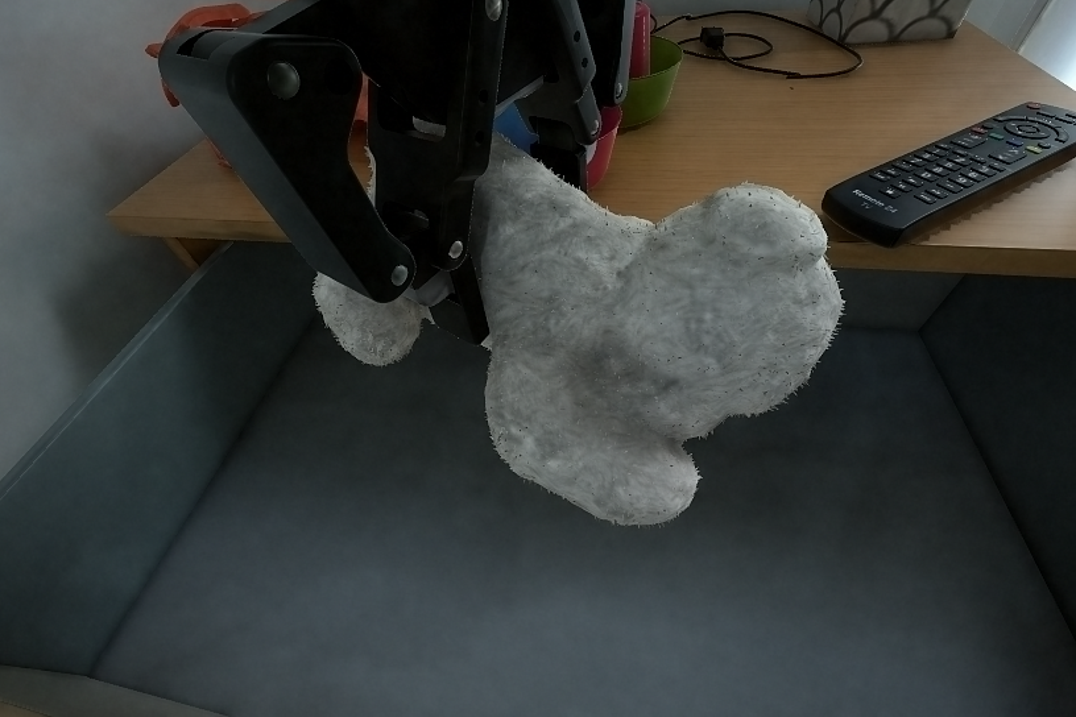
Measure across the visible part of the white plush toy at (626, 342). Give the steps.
Real span ≈ 9.3 cm
Edges: (485, 315), (809, 378)
Span in the image = √((809 − 485)² + (378 − 315)²) = 330 px
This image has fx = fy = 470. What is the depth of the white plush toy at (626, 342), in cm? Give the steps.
Depth = focal length × real span ÷ span in the image = 470 × 9.3 ÷ 330 = 13.2 cm
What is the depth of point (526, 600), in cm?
37.4
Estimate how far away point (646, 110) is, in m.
0.403
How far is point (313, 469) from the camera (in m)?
0.468
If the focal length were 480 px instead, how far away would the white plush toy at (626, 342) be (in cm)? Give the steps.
Depth = focal length × real span ÷ span in the image = 480 × 9.3 ÷ 330 = 13.5 cm
